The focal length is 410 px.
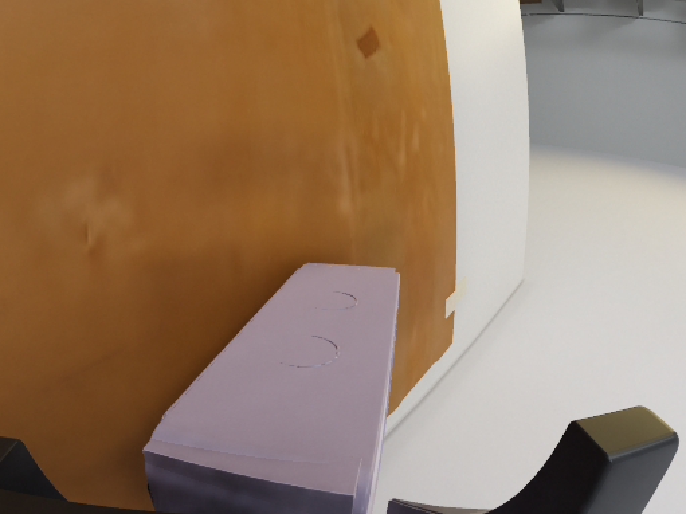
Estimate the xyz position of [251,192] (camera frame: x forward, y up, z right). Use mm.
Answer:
(186, 30, -42)

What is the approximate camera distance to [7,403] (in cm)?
10.9

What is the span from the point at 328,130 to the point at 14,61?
0.158 metres

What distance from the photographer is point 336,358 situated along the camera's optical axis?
117mm

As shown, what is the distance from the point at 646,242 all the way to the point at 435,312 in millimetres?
681

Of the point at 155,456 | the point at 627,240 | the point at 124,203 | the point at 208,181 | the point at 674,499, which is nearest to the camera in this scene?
the point at 155,456

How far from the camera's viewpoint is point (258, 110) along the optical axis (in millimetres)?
181

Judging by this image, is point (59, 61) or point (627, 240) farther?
point (627, 240)

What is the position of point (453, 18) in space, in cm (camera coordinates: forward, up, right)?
(32.0, 21.5, 10.4)

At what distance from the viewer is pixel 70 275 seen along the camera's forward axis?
12.6 cm

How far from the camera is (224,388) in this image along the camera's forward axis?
0.098 metres

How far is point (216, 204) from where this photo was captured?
0.173 meters

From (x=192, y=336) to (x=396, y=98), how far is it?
0.199 metres

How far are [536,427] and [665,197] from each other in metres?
1.163

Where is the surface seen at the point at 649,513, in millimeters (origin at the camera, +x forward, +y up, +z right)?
(222, -192, 260)

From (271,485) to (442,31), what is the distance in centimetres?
34.0

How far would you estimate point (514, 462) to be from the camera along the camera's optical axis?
30.2cm

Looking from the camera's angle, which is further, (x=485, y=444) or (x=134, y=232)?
(x=485, y=444)

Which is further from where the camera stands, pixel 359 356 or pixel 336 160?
pixel 336 160

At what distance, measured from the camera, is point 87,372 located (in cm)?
13.5

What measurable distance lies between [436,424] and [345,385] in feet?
0.967

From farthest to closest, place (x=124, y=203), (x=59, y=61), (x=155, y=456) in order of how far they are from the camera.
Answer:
1. (x=124, y=203)
2. (x=59, y=61)
3. (x=155, y=456)

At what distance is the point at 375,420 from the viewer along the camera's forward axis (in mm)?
90
